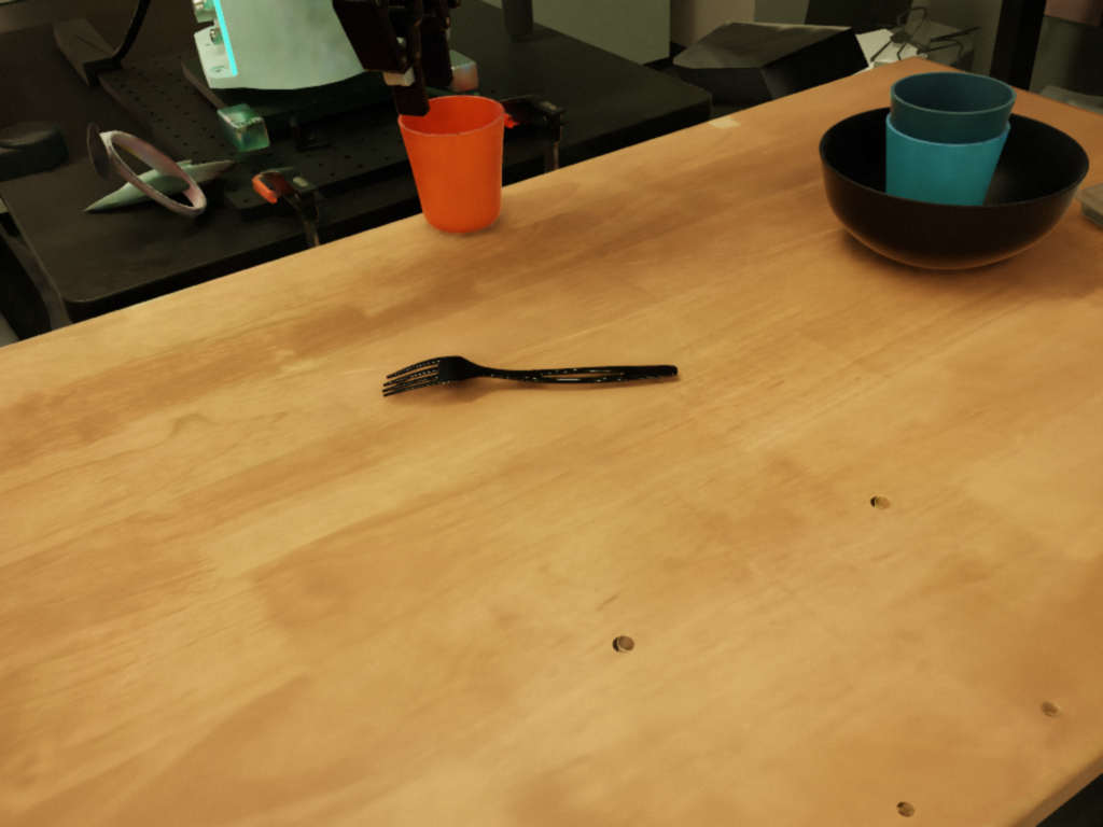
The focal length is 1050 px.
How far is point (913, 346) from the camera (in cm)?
64.3
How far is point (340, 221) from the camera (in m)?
0.836
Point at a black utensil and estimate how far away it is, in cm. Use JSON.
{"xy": [456, 368], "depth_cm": 62.6}
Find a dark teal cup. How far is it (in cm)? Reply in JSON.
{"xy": [940, 99], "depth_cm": 72.0}
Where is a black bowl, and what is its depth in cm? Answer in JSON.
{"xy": [943, 236], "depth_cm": 66.0}
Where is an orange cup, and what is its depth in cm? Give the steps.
Pixel: (455, 201)
Edges: (451, 96), (451, 233)
Span in the image = 233 - 96 = 137 px
Real span ≈ 10.6 cm
Distance = focal length * real span / span in the image = 1050 * 10.6 / 137 = 81.2 cm
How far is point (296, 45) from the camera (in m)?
0.897
